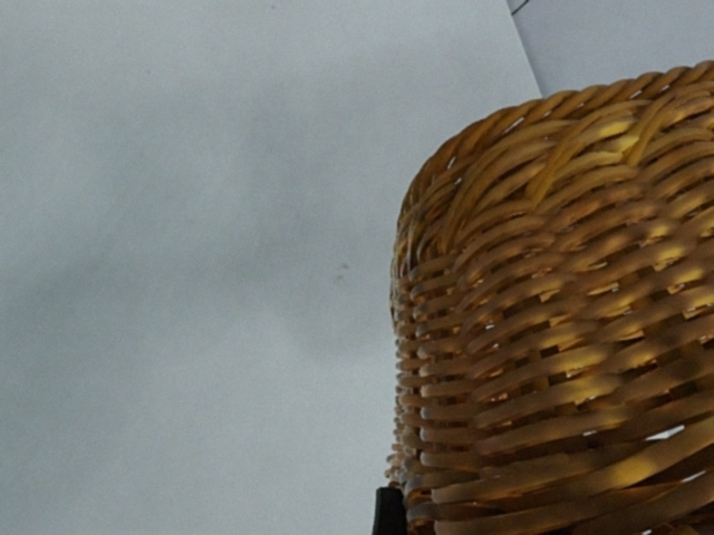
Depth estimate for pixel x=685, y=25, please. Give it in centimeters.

42.0

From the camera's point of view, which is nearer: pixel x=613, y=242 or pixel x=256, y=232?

pixel x=613, y=242

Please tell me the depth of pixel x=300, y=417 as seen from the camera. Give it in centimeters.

30.6

